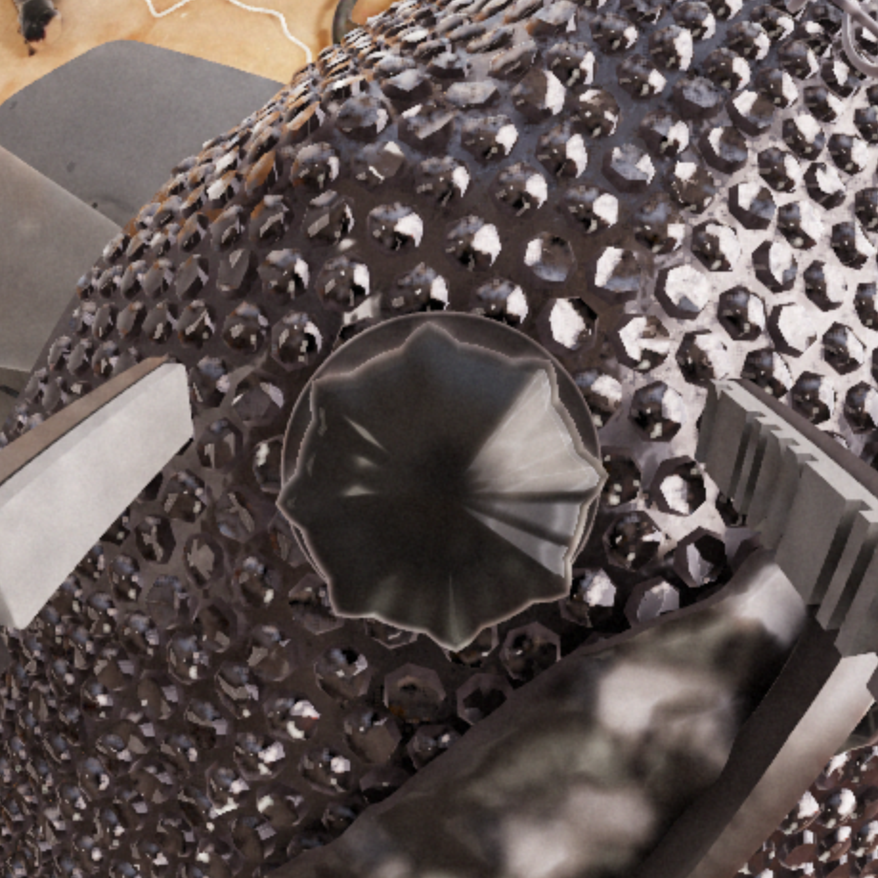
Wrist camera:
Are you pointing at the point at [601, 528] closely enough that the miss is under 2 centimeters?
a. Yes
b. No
b
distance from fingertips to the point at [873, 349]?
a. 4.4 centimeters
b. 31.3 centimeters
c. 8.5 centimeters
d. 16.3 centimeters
c
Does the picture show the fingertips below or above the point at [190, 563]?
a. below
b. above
b
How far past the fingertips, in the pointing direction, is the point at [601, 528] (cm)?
0.6 centimeters
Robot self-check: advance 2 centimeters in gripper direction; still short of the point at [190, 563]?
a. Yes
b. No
b
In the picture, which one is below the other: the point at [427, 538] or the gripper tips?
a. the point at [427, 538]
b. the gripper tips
a
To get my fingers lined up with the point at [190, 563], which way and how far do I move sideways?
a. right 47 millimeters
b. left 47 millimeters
b
